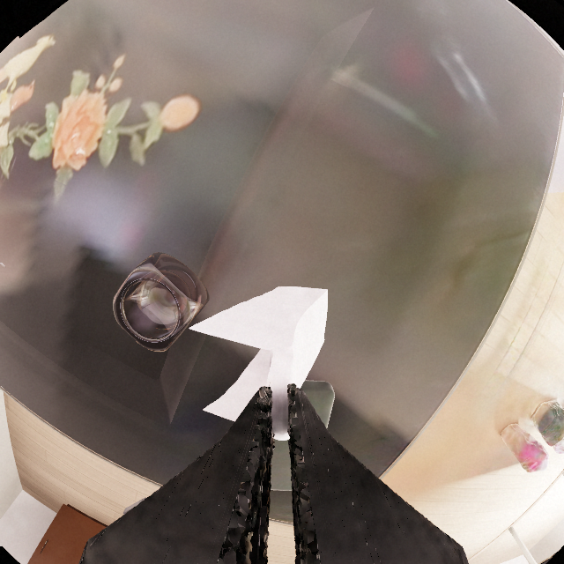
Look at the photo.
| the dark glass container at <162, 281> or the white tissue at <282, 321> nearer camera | white tissue |
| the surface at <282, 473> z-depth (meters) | 0.274 |
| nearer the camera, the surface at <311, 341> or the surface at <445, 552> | surface at <445, 552> |
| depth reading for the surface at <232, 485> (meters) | 0.042 |
